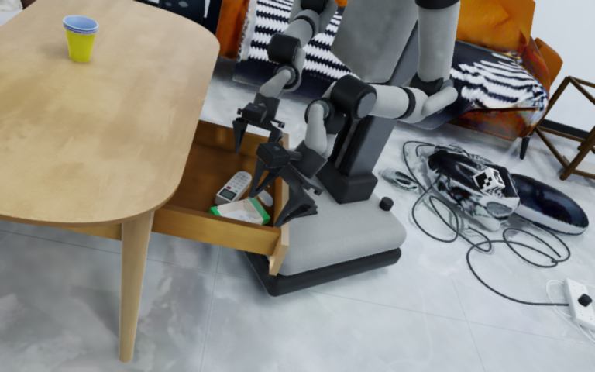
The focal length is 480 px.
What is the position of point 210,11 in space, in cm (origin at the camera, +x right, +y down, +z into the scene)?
(-44.8, -89.8, 245.0)

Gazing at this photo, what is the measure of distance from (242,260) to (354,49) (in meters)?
0.68

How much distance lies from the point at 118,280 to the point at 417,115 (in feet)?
2.78

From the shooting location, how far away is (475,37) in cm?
252.6

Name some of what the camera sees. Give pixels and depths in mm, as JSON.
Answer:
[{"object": "white remote control", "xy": [235, 191], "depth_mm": 1072}, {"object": "power strip", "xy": [583, 305], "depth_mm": 1697}, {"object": "wire rimmed glasses", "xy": [253, 211], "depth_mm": 1026}]

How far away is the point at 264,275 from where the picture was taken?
127.9 cm

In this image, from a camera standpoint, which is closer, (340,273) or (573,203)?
(340,273)

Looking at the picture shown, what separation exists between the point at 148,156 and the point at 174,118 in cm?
16.3

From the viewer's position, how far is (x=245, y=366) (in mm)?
1150

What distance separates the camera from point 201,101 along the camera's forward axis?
1162 millimetres

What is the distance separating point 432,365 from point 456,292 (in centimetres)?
34.1

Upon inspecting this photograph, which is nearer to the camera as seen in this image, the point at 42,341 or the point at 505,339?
the point at 42,341

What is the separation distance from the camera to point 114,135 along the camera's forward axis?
95.8cm

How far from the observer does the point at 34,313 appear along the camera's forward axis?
1093mm

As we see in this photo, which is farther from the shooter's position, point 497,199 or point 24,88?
point 497,199

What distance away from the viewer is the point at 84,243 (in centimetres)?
128.7

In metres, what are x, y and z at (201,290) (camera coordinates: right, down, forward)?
(-0.258, 0.281, 1.285)

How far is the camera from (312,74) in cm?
220.1
